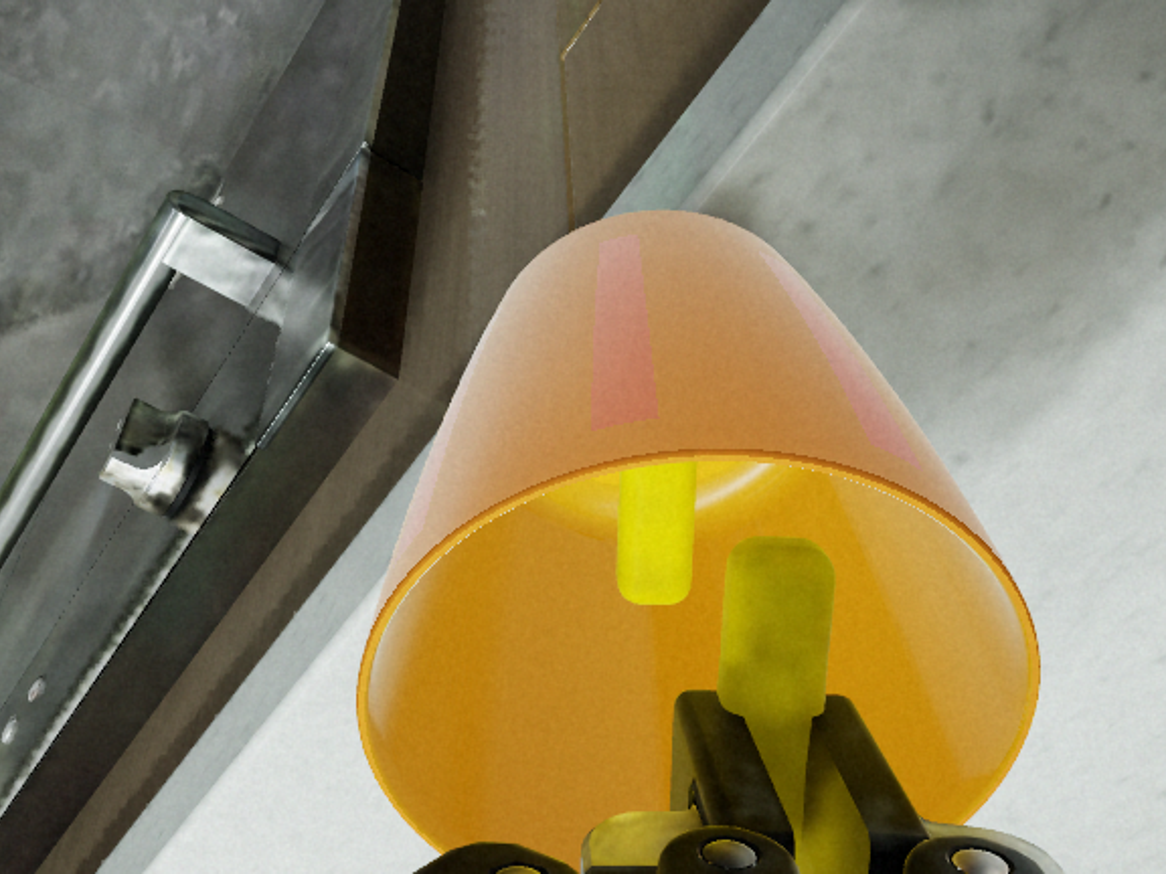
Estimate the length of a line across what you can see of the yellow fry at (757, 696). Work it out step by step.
Actual size ~ 1.2 cm
Endpoints: (716, 693), (823, 702)
Size in the image = sqrt((823 - 716)**2 + (702 - 693)**2) = 107 px
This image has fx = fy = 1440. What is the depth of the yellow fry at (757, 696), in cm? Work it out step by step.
Depth = focal length * actual size / size in the image = 1440 * 1.2 / 107 = 16.1 cm
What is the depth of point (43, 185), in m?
1.198
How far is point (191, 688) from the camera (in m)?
0.453
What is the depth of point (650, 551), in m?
0.218
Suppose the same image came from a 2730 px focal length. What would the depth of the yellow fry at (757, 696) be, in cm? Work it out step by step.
Depth = focal length * actual size / size in the image = 2730 * 1.2 / 107 = 30.6 cm
